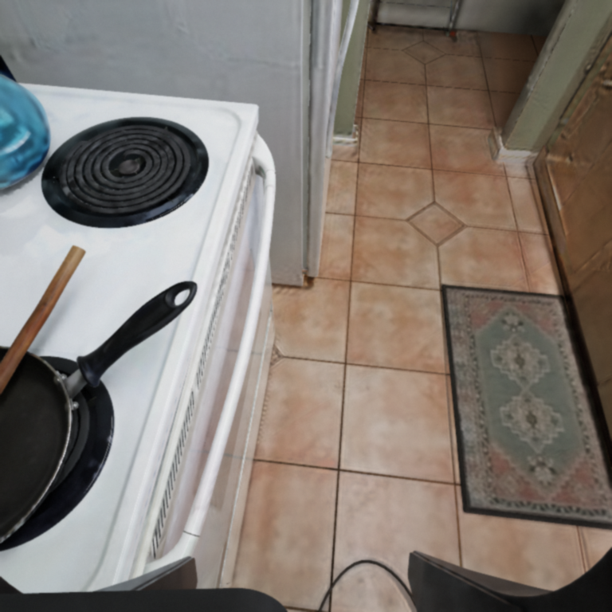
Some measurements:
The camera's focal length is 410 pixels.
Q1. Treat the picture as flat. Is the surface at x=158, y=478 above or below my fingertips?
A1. The surface at x=158, y=478 appears above the fingertips in the picture.

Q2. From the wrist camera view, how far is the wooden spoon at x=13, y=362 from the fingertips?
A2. Looks like 392 millimetres.

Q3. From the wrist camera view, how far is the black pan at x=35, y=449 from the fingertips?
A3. Looks like 374 millimetres.

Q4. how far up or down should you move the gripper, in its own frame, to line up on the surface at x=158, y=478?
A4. You'd move 191 millimetres down.

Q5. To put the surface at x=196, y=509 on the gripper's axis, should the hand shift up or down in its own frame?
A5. Move down.

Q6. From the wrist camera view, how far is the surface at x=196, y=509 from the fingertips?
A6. Looks like 354 millimetres.

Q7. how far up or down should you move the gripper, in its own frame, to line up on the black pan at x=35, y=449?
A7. Shift 130 millimetres down.

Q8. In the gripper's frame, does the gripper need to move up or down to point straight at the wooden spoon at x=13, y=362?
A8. It's down in the gripper's frame.

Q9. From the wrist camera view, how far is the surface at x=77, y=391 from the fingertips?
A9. Looks like 342 millimetres.

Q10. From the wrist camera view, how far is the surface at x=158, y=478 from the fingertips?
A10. Looks like 360 millimetres.

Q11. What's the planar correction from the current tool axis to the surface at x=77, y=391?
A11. You'd move 217 millimetres left and 77 millimetres down.

